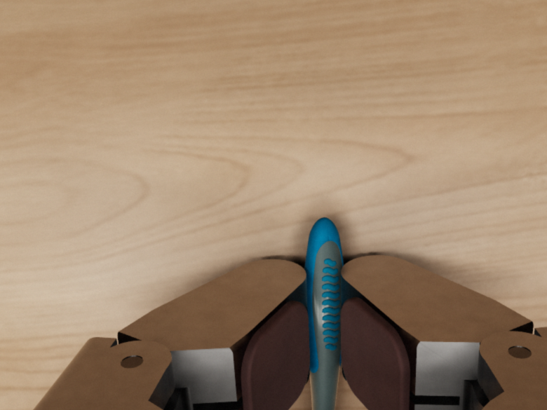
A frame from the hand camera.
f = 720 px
The camera's distance to pixel 76,18 comes out to 19.1 cm.
The range from the camera to pixel 324,104 is 19.7 cm.
From the viewpoint of this photo, pixel 350,31 is 18.9 cm away.
Relative to the camera, pixel 536,172 sits at a depth of 20.2 cm.
Going straight from pixel 348,44 to pixel 463,254 covers 7.1 cm.
distance from pixel 536,172 to pixel 76,18 is roughly 13.2 cm
